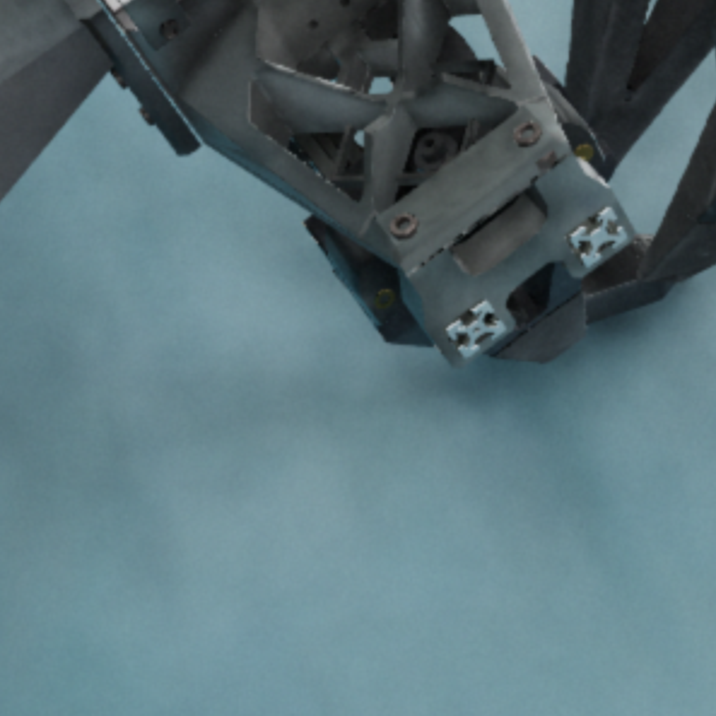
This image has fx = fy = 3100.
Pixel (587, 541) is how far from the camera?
From the viewpoint of this photo, pixel (587, 541) is 26.8 inches away.
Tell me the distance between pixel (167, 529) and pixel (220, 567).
Taking depth into account, pixel (167, 529) and pixel (220, 567) are 0.7 inches apart.
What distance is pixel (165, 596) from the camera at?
The camera's distance to pixel (165, 596) comes out to 26.4 inches.
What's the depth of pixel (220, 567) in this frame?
The scene depth at pixel (220, 567) is 26.6 inches.
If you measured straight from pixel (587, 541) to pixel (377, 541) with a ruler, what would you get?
From pixel (587, 541) to pixel (377, 541) it is 1.8 inches.
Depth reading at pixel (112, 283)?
Looking through the camera, pixel (112, 283) is about 29.4 inches away.
